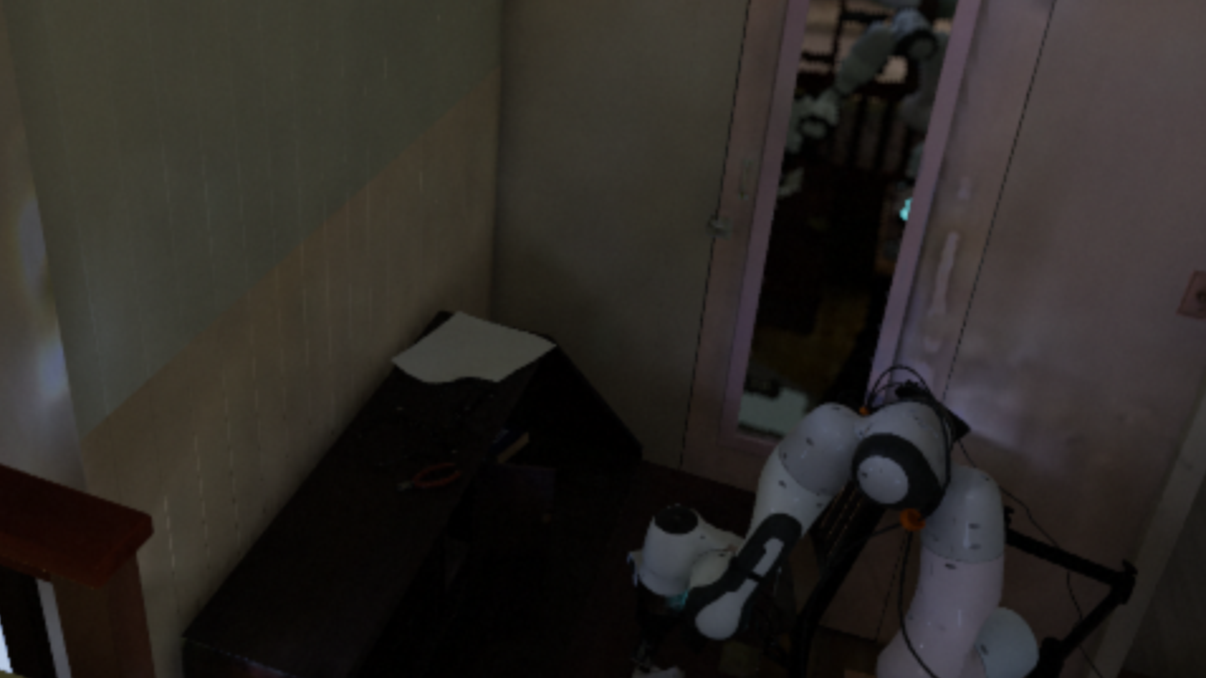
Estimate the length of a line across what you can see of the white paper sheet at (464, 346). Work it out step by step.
Physical span ≈ 31.0 cm
Edges: (409, 346), (553, 346)
Span in pixels = 553 − 409 = 144 px
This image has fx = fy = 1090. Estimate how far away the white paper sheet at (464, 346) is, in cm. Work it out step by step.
Distance from the camera = focal length × physical span / span in pixels = 1090 × 31.0 / 144 = 234.7 cm
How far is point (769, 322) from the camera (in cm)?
270.4
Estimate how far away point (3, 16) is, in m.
1.080
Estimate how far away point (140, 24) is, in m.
1.311
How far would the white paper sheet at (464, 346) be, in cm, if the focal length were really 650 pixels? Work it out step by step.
Distance from the camera = focal length × physical span / span in pixels = 650 × 31.0 / 144 = 139.9 cm
